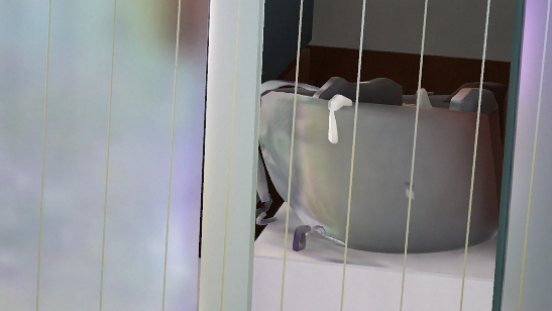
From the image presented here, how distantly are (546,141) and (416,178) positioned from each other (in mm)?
517

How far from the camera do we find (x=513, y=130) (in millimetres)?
2110

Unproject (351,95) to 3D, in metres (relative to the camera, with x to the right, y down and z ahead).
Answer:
(0.077, -0.061, 2.584)

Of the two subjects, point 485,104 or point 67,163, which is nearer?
point 67,163

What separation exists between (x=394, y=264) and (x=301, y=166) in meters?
0.140

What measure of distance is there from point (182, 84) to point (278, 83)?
1.950 ft

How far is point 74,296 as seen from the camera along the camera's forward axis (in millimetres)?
2168

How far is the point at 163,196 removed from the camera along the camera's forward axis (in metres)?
2.131

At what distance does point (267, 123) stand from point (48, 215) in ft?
1.667

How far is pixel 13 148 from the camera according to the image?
2.146 meters

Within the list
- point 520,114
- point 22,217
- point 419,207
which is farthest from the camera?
point 419,207

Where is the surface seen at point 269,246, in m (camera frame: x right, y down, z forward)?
(-0.006, 0.094, 2.594)

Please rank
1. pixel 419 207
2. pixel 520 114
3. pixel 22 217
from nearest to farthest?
pixel 520 114, pixel 22 217, pixel 419 207

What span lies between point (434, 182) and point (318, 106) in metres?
0.140

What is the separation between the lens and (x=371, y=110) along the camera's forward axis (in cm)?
253.3

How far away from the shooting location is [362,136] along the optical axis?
8.300 feet

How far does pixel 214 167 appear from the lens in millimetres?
2101

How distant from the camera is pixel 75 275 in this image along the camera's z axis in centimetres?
216.3

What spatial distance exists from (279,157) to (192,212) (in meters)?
0.494

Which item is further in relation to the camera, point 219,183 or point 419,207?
point 419,207

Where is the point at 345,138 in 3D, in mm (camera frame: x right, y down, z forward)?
(70, -17, 2538)

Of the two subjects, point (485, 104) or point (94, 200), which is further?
point (485, 104)

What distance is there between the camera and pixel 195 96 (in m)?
2.106
